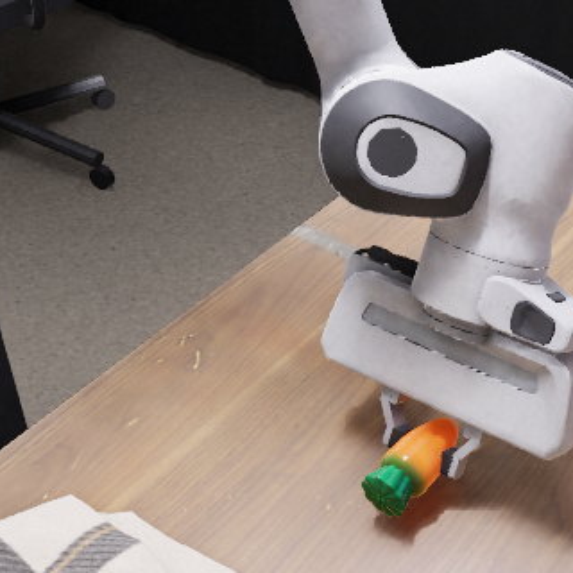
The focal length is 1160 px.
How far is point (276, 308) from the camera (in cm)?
102.3
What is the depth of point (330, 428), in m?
0.910
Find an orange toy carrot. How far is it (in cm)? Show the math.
Pixel: (391, 498)
Endpoints: (394, 446), (433, 483)
Span in pixels = √((433 - 394)² + (483 - 446)²) = 54 px
Physical span ≈ 3.9 cm
Depth = focal length · physical span / span in pixels = 1160 · 3.9 / 54 = 83.8 cm
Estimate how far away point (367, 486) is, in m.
0.816
